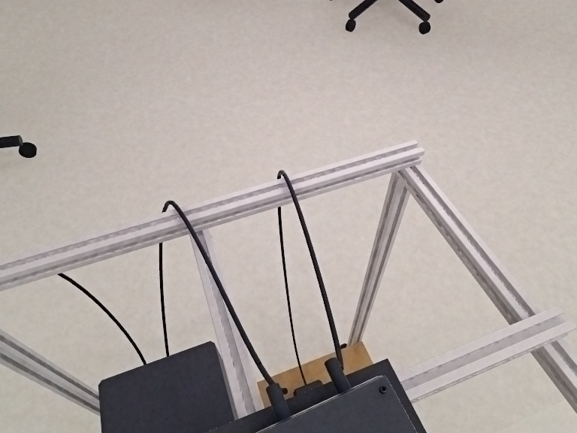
Operator: What distance separates the spot at pixel (212, 352) from the camera?
A: 54.6 cm
B: 104.3 cm
Robot: A
Operator: Which has more distance from the camera: the spot at pixel (33, 252) or the spot at pixel (514, 347)?
A: the spot at pixel (514, 347)
B: the spot at pixel (33, 252)
Robot: B
Operator: Using depth, how far is the spot at pixel (184, 426) from the spot at pixel (212, 352)?
A: 9.4 cm
B: 18.4 cm
C: 69.7 cm
D: 35.8 cm
Robot: A
Operator: Estimate how far from the lens the spot at pixel (184, 426) is.
A: 49.1 cm
B: 72.9 cm
Robot: A
